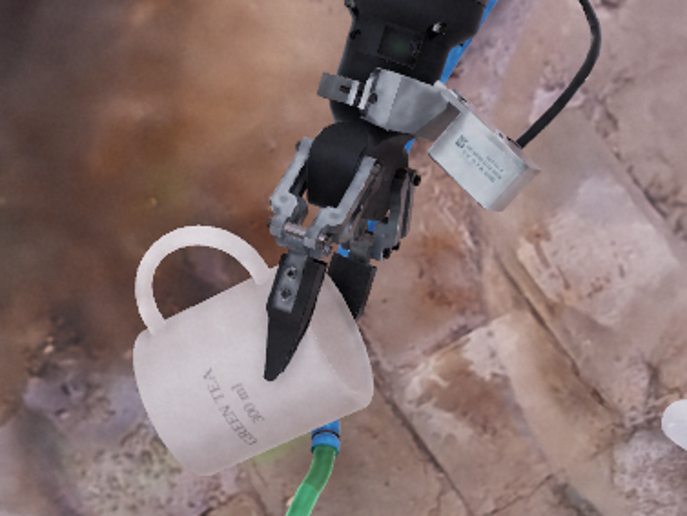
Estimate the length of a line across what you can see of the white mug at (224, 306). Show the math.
Physical size ≈ 11.7 cm
Edges: (189, 226), (284, 442)
Apparent size = √((284 − 189)² + (442 − 226)²) = 236 px
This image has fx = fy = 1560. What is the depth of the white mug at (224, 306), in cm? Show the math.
Depth = focal length × physical size / apparent size = 1560 × 11.7 / 236 = 77.3 cm
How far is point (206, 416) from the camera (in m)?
0.767
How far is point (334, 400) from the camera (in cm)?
75.7
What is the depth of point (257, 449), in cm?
78.8
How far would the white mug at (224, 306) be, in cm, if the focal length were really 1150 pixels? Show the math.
Depth = focal length × physical size / apparent size = 1150 × 11.7 / 236 = 57.0 cm
